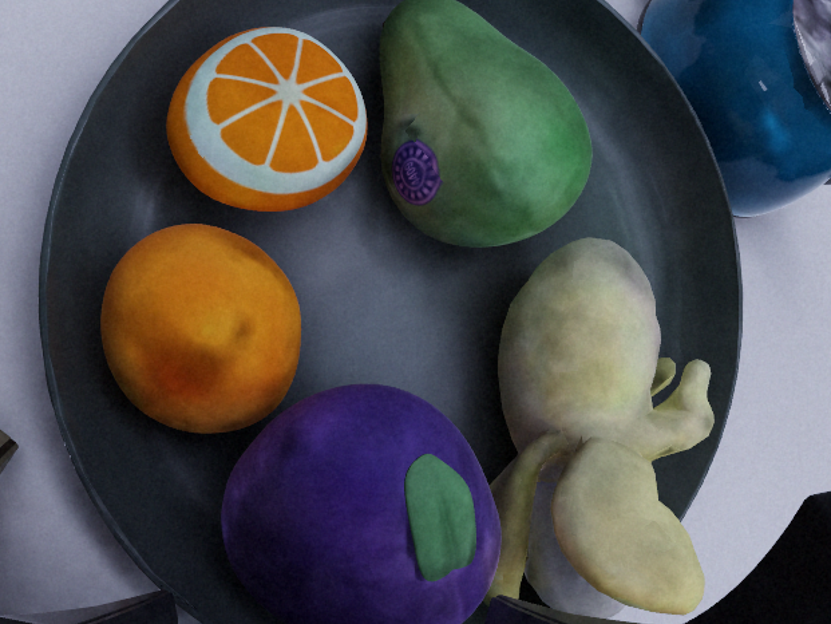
Would a 3 inches slot accommodate the orange toy food at 192,301 widthwise?
Yes

Is the width of the green toy food at 463,85 above 1 inch?
Yes

